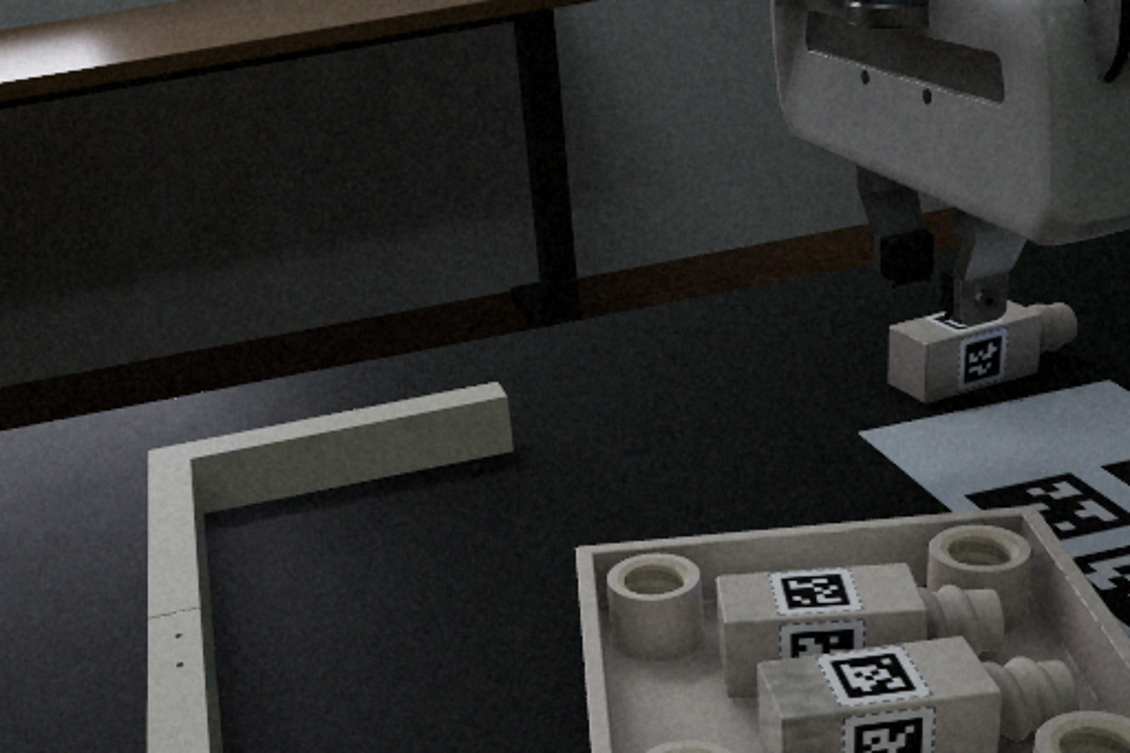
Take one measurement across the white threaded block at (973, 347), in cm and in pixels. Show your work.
True span ≈ 9.1 cm
Endpoints: (889, 368), (1076, 322)
Apparent span = √((1076 - 889)² + (368 - 322)²) = 193 px
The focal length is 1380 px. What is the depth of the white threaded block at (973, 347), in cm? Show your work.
Distance from the camera = focal length × true span / apparent span = 1380 × 9.1 / 193 = 65.1 cm
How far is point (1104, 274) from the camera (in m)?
0.757
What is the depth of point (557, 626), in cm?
51.9
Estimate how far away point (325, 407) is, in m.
0.742
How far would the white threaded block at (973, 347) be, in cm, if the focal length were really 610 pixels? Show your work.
Distance from the camera = focal length × true span / apparent span = 610 × 9.1 / 193 = 28.8 cm
